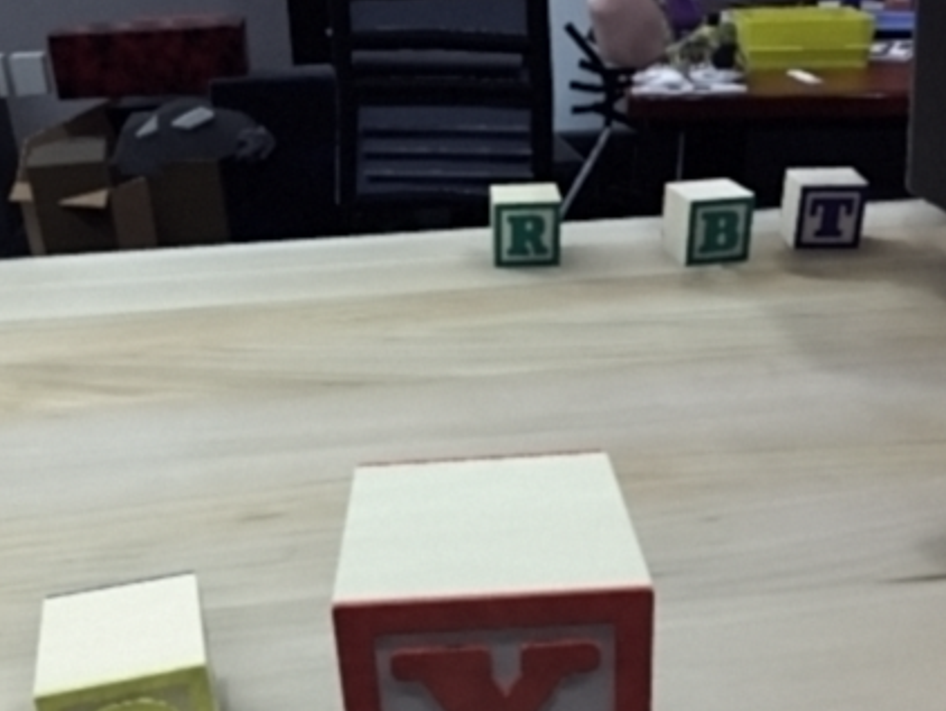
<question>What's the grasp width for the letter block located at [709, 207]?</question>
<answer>3.9 centimeters</answer>
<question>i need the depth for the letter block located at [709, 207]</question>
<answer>44.1 centimeters</answer>
